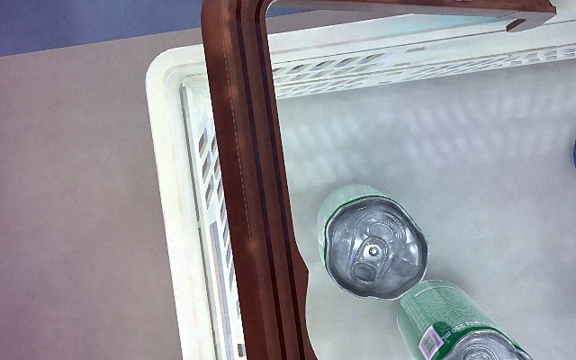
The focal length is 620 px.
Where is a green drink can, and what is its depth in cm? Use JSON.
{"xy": [368, 246], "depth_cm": 29.8}
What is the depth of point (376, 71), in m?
0.336
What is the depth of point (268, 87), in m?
0.143
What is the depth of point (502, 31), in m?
0.260
